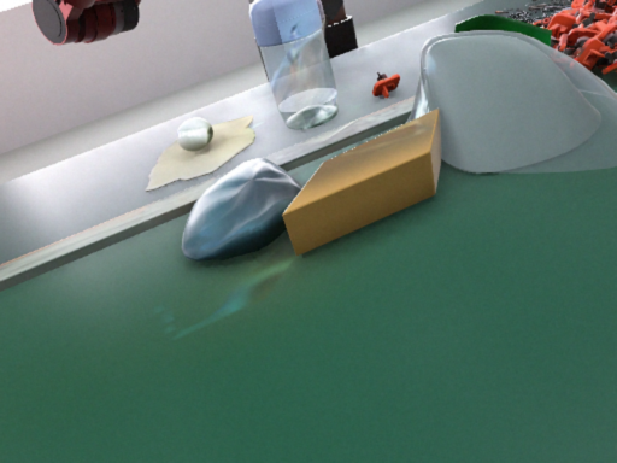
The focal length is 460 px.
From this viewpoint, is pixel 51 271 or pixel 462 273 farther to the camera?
pixel 51 271

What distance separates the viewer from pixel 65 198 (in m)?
0.59

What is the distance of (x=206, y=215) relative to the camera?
16.38 inches

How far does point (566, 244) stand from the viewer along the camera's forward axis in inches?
12.04

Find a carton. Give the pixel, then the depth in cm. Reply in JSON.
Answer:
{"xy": [376, 186], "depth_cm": 36.4}

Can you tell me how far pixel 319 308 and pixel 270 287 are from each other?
0.05 metres

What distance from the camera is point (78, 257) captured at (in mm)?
468

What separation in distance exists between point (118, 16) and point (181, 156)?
334 millimetres

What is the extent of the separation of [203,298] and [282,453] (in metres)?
0.16

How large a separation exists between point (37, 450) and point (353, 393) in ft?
0.65

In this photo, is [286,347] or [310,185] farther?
[310,185]

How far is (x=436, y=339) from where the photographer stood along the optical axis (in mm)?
270

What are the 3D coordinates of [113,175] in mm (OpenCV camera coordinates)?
(-261, -75, 613)

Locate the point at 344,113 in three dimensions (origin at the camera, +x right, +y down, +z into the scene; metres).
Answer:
(0.045, -0.148, 0.577)

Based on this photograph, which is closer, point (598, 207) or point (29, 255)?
point (598, 207)

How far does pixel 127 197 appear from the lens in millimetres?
541

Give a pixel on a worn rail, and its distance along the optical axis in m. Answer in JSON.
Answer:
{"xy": [46, 259], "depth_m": 0.463}

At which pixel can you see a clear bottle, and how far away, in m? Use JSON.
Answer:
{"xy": [312, 74], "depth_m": 0.527}

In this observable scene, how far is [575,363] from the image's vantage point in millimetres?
235

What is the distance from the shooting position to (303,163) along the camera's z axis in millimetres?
510
